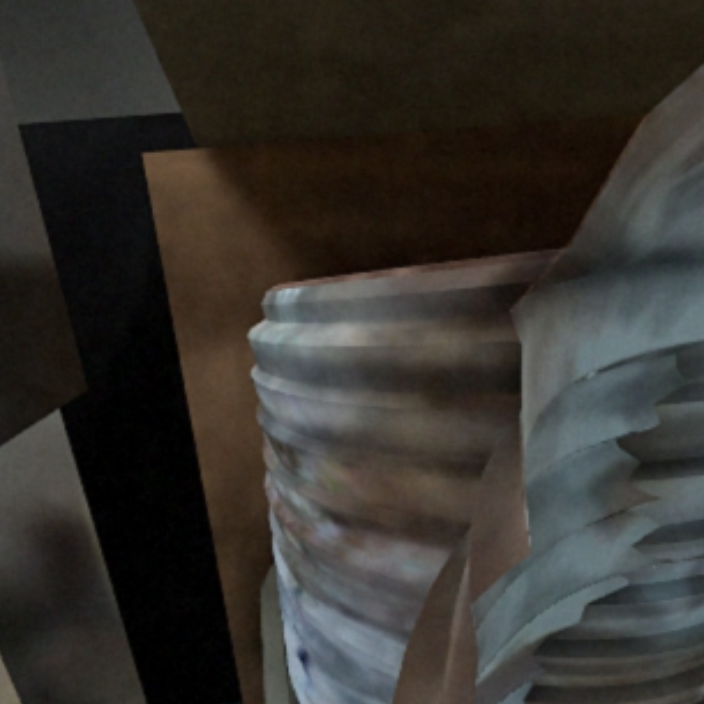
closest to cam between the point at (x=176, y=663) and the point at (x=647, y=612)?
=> the point at (x=647, y=612)
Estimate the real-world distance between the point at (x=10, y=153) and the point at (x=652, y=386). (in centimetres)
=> 16.4 centimeters
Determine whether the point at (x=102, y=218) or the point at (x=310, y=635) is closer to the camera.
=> the point at (x=310, y=635)
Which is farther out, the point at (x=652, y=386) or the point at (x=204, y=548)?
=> the point at (x=204, y=548)
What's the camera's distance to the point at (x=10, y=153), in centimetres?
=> 13.1 centimeters
